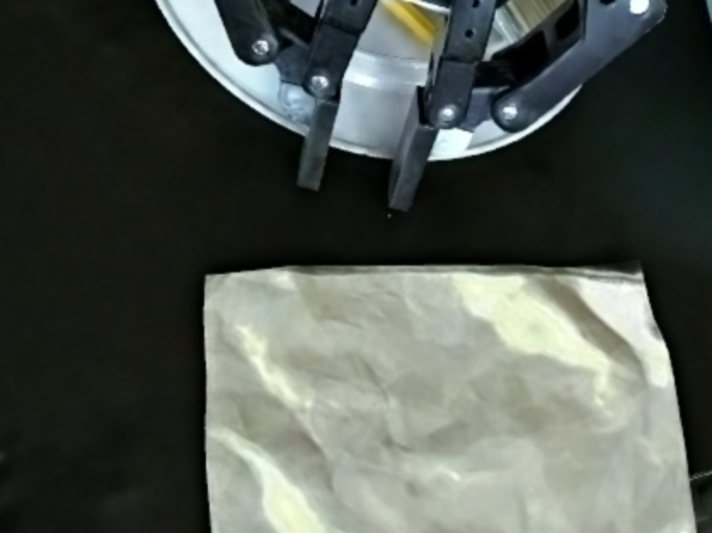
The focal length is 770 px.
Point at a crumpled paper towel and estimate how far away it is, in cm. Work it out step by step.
Pixel: (578, 465)
Opposite edges: (206, 445), (676, 393)
Size in pixels = √((676 − 206)² + (445 − 393)²) = 473 px
Real size ≈ 16.4 cm
Depth = focal length × real size / size in pixels = 770 × 16.4 / 473 = 26.7 cm
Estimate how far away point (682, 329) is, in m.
0.297
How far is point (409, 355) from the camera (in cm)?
26.2
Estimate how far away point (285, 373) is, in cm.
24.6
